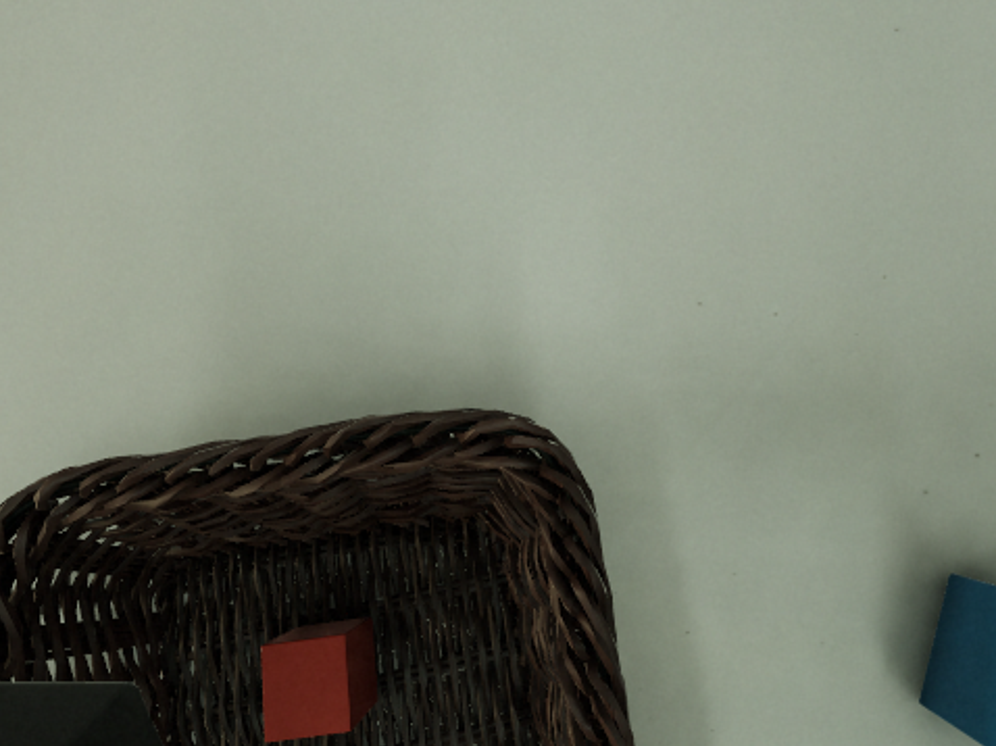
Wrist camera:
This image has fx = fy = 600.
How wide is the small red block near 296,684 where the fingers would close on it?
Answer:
0.039 m
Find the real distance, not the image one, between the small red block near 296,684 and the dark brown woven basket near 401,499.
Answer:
0.066 m
